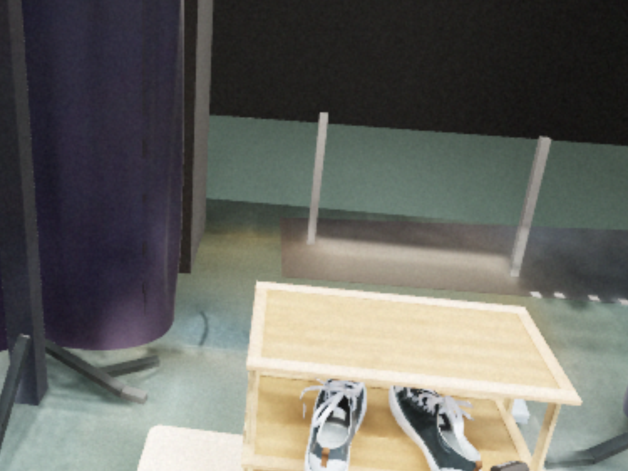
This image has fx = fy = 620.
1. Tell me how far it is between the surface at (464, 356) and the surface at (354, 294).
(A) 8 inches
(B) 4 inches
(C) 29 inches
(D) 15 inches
(A)
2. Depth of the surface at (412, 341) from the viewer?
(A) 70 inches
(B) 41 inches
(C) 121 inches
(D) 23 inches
(B)
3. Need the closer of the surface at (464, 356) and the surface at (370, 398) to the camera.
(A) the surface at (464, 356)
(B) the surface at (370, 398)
(A)
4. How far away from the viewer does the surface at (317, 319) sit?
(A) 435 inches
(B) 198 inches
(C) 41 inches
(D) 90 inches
(C)
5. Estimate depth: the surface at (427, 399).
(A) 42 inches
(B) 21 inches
(A)
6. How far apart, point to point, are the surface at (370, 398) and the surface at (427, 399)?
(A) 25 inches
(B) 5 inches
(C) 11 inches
(B)
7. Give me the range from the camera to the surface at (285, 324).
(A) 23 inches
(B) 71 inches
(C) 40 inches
(C)
